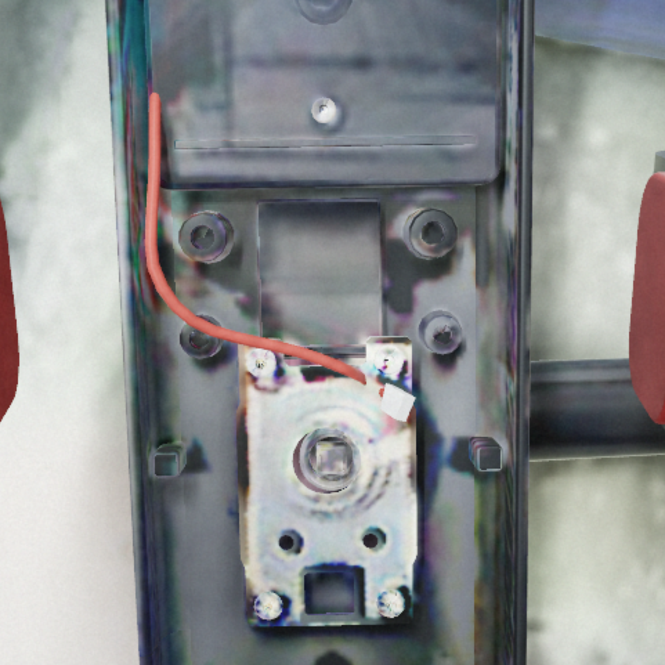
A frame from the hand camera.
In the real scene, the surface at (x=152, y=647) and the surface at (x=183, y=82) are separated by 10.5 cm, point to point.
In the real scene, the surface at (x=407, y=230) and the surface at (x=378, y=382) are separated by 2.9 cm, point to point.
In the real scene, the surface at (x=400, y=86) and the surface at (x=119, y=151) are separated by 5.1 cm, point to point.
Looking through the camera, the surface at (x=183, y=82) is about 18.3 cm away.
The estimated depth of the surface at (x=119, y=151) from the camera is 18.2 cm.
